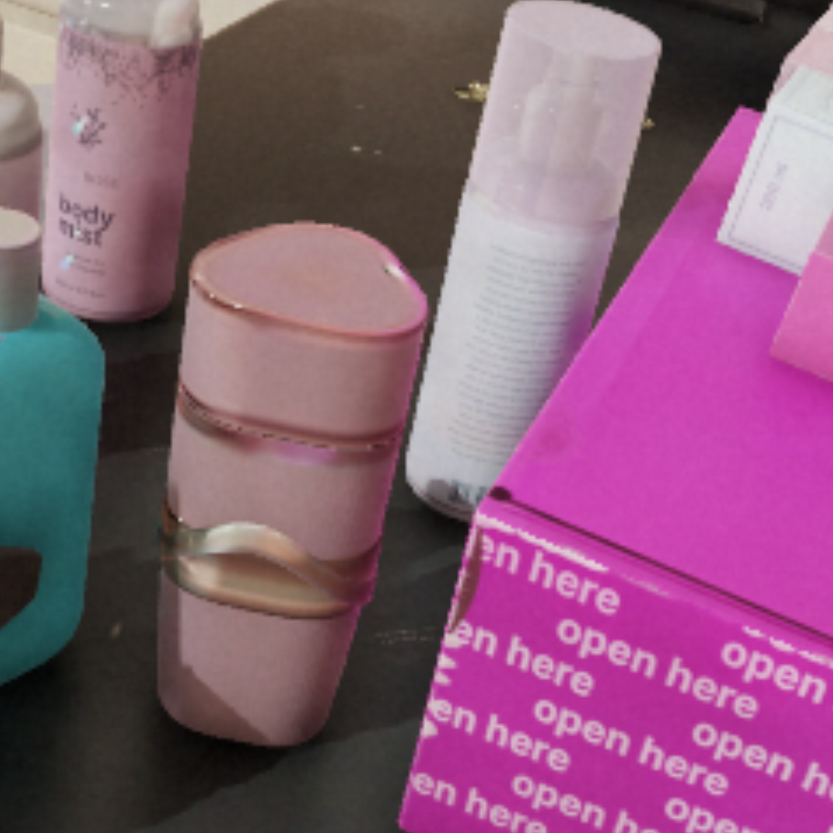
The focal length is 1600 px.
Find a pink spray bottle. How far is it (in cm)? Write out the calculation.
Location: (134, 8)
Endpoints: (52, 88), (195, 97)
Size in pixels = √((195 - 52)² + (97 - 88)²) = 143 px
True size ≈ 5.1 cm
Distance from the camera = focal length · true size / size in pixels = 1600 · 5.1 / 143 = 57.1 cm
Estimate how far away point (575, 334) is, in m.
0.530
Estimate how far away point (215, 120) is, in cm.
81.8
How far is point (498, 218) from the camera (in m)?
0.505
